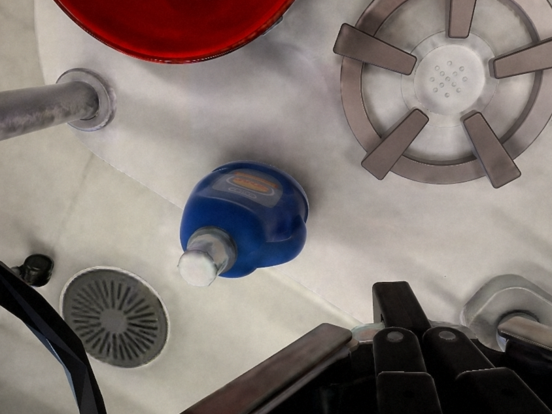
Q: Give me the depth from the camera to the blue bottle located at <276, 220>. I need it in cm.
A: 27.0
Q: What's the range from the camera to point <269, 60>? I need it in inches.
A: 12.1
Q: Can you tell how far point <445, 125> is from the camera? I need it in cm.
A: 28.4
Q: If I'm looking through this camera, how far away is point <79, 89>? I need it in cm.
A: 31.3
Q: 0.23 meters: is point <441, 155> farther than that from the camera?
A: Yes.
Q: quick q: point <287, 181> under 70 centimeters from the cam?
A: Yes.
